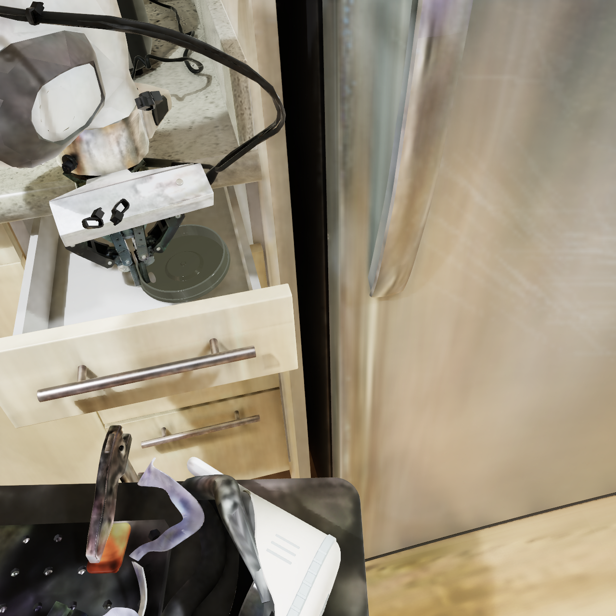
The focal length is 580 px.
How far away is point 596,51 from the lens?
0.508 m

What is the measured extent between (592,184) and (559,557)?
2.836 ft

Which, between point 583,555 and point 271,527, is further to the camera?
point 583,555

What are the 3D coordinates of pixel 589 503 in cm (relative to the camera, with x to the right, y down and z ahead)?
(60.6, 42.0, 124.4)

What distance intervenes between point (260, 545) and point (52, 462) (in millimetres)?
782

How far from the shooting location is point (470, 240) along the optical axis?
0.627 m

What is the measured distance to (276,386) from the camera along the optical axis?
3.296 ft

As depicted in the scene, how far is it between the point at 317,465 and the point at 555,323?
0.629 m

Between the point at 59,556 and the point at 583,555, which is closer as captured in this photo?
the point at 59,556

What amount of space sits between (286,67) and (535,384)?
1.867 ft

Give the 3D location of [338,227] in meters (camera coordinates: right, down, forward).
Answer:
(0.031, -0.082, 0.589)

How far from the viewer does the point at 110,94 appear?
0.480 metres

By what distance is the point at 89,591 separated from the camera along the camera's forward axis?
1.403ft

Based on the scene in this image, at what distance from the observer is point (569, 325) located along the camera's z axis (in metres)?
0.780

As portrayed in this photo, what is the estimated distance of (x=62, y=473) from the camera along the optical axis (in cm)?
103.2

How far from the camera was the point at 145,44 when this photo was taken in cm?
82.2

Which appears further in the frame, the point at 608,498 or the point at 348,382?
the point at 608,498
